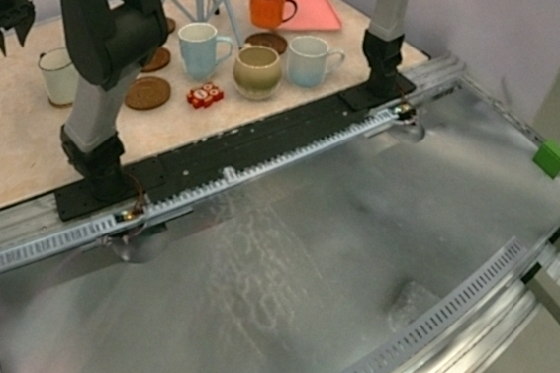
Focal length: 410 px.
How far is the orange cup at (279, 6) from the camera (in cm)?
99.9
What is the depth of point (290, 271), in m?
0.57
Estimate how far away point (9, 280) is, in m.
0.55
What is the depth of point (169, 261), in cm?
58.6
